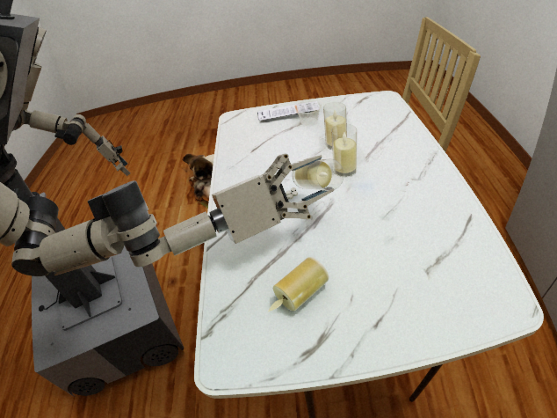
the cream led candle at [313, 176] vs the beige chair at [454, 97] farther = the beige chair
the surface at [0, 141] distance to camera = 23.5 in
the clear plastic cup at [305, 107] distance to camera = 36.1 in
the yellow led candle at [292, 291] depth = 19.2 in
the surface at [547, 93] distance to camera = 55.4 in
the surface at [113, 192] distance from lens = 17.7 in
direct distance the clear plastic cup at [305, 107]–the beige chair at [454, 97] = 25.4 in
